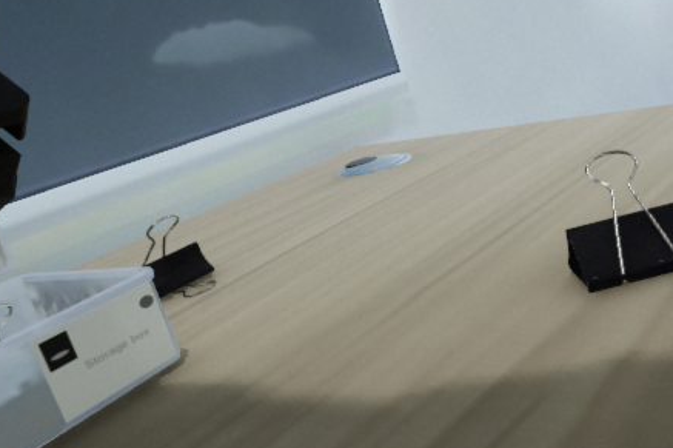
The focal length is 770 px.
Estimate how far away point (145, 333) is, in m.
0.30
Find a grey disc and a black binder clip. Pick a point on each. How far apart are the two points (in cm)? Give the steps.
Grey disc: at (370, 167), depth: about 64.9 cm
Black binder clip: at (652, 256), depth: about 29.1 cm
Gap in the image plane: about 17.3 cm
Depth gap = 64.9 - 29.1 = 35.8 cm
Total distance = sqrt(gap in the image plane^2 + depth gap^2) = sqrt(17.3^2 + 35.8^2) = 39.8 cm
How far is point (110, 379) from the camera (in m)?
0.29
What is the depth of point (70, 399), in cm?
27.5
